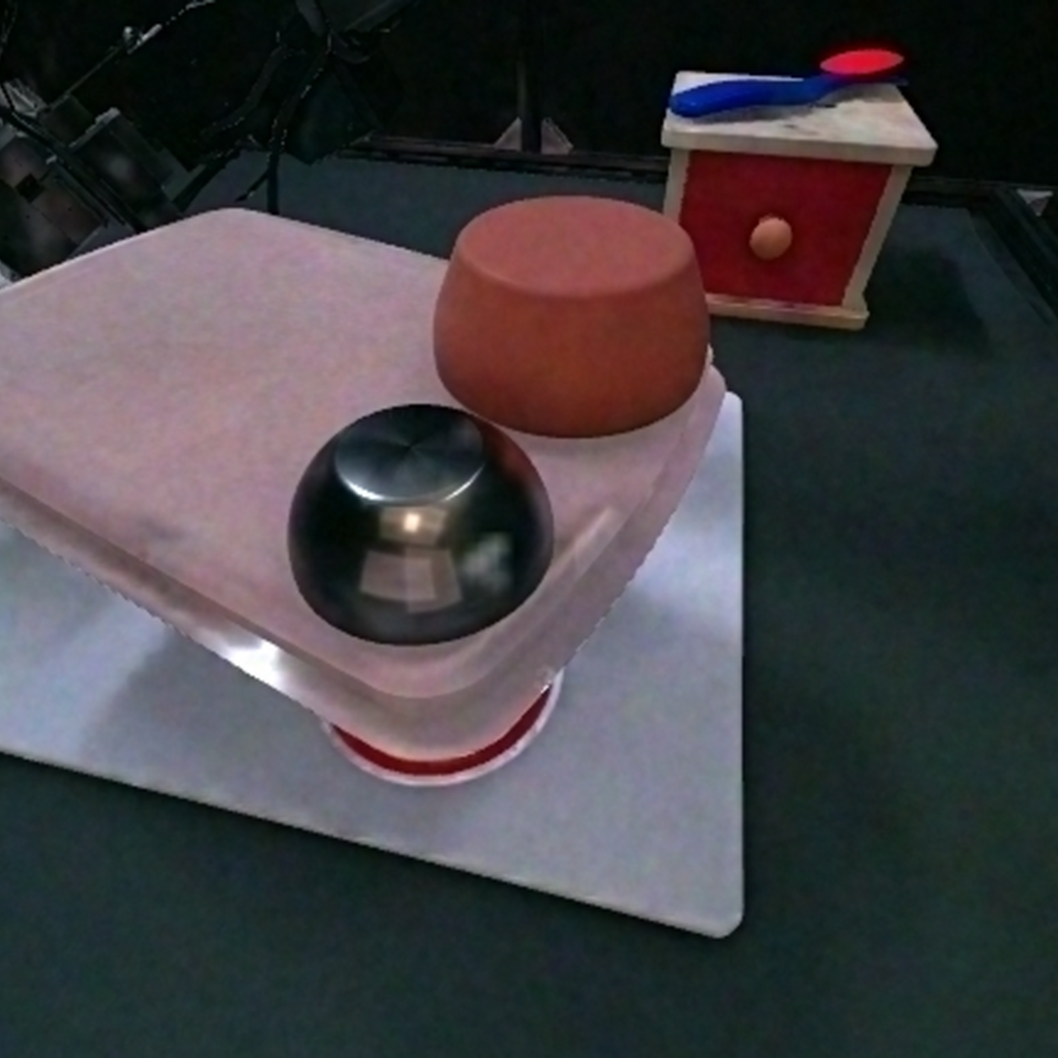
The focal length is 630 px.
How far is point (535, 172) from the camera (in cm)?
63.0
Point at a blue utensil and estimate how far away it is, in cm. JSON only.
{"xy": [694, 99], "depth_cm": 36.7}
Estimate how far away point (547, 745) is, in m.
0.216
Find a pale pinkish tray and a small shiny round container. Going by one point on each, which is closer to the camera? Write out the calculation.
Pale pinkish tray: at (253, 346), depth ≈ 17.4 cm
Small shiny round container: at (432, 493), depth ≈ 10.1 cm
Depths: 10.1 < 17.4
Closer to the camera: small shiny round container
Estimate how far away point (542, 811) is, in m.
0.201
